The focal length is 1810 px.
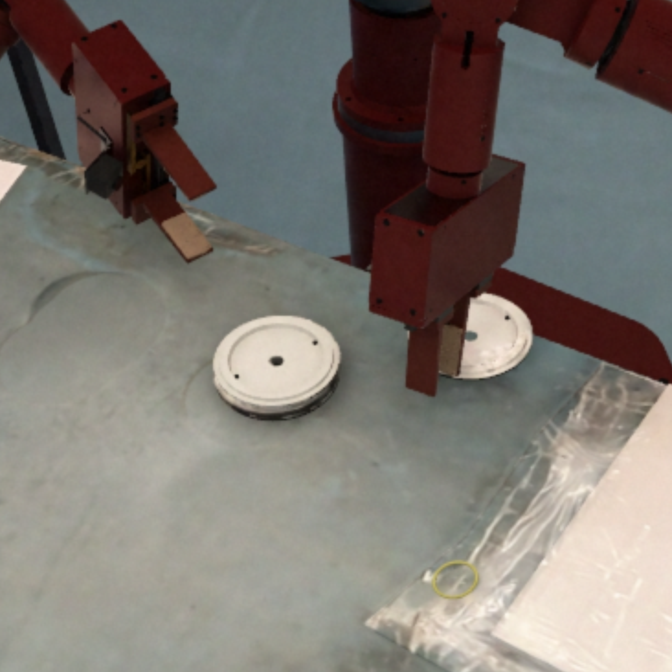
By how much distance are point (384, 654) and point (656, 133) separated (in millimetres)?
1805

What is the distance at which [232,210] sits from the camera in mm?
2769

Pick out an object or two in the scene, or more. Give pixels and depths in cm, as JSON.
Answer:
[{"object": "flat white rectangular sheet", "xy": [625, 639], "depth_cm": 116.9}]

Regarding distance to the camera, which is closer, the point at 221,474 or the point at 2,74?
the point at 221,474

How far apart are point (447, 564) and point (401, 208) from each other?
241 mm

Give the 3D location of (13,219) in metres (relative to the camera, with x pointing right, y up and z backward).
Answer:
(-0.271, 0.098, -1.513)

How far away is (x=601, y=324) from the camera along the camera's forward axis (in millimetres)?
2207

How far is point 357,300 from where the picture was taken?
1419 mm

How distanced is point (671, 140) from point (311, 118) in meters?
0.566

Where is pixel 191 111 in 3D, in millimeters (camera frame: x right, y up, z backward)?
(-235, 367, -2952)

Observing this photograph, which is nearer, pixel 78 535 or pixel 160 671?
pixel 160 671

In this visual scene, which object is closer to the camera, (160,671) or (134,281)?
(160,671)

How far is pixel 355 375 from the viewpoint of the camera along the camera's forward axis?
1361 millimetres

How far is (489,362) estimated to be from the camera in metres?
1.359

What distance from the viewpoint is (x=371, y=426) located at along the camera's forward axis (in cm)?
132.2

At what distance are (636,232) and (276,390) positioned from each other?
57.10 inches

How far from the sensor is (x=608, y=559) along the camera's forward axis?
121.6cm

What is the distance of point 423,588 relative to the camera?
1213 millimetres
